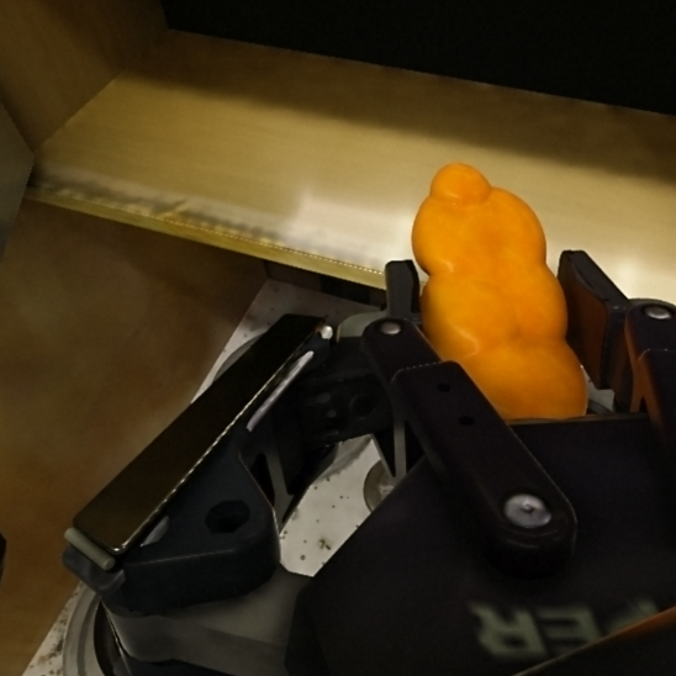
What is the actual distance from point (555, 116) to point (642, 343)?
19.5 cm

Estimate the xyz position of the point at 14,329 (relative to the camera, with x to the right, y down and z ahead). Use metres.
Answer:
(-0.154, -0.005, 0.305)

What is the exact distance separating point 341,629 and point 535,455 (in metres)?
0.039

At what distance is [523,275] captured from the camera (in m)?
0.152

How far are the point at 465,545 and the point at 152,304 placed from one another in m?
0.355

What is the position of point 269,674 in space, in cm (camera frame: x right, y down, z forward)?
(-0.8, 4.2, 7.9)

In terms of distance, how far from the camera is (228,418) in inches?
3.73

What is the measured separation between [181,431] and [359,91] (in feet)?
0.793

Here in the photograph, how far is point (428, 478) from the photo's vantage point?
89mm

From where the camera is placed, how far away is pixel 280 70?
30.7 cm

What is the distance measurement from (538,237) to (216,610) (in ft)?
0.395

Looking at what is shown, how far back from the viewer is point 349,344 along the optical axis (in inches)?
5.11

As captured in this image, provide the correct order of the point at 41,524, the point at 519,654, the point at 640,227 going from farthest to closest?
the point at 41,524
the point at 640,227
the point at 519,654

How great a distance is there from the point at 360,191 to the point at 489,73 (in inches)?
3.88

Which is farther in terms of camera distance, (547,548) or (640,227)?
(640,227)

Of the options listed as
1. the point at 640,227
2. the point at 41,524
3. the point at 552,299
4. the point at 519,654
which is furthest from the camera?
the point at 41,524

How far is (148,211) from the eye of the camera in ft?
0.832

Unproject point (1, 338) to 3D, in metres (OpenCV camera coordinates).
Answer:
(-0.156, -0.001, 0.300)

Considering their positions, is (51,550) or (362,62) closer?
(362,62)

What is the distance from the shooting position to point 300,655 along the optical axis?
0.070 meters

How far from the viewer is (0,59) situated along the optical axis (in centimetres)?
25.6

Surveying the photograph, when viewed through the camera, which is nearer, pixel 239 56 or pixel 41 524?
pixel 239 56

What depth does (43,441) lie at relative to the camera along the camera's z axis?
0.347m
